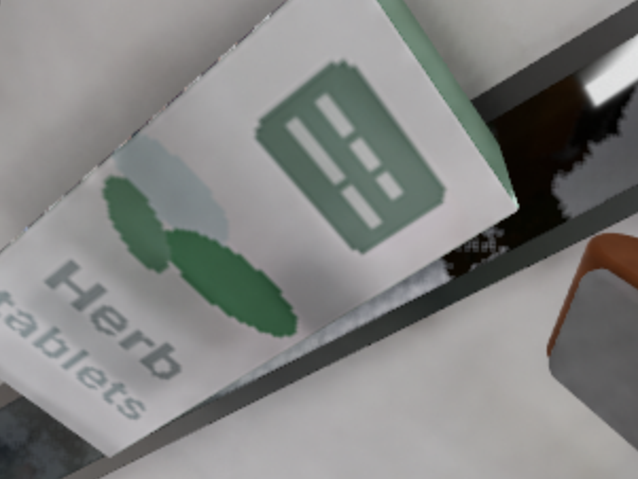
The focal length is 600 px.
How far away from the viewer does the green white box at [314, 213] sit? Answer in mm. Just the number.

124

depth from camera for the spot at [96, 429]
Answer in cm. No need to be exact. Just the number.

16

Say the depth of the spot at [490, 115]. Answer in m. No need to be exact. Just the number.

0.15

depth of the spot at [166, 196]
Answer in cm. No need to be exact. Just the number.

13

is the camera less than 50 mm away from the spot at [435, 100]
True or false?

False.

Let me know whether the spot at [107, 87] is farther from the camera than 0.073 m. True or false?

True.

